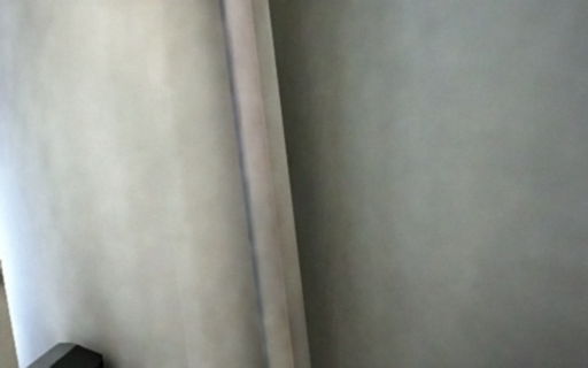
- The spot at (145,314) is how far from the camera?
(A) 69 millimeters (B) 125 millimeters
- (A)
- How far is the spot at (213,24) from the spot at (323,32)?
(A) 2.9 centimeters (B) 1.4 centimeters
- (A)
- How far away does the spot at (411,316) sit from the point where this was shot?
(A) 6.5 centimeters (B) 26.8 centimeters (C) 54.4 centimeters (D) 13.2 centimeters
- (A)
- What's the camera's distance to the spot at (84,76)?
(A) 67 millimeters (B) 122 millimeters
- (A)
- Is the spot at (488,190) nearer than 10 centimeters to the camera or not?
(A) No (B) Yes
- (B)
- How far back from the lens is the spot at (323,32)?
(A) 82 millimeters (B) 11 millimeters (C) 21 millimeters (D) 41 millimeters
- (A)
